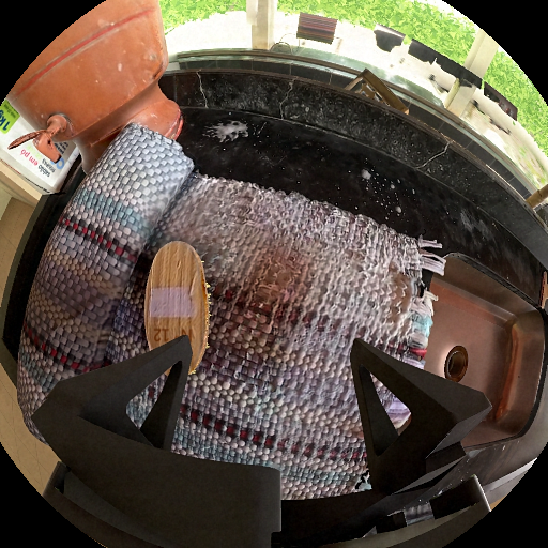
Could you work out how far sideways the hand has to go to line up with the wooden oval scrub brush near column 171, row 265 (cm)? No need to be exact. 9 left
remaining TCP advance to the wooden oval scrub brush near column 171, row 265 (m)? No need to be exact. 0.09
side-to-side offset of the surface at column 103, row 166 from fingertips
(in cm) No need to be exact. 19 left
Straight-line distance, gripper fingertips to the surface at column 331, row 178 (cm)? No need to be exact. 23
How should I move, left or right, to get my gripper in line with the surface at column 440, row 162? right
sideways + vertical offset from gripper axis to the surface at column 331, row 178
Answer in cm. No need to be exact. 7 right, 9 up
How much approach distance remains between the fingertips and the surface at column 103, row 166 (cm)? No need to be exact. 11
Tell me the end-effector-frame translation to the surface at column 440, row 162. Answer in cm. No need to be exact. 25 right, 14 up, 20 forward
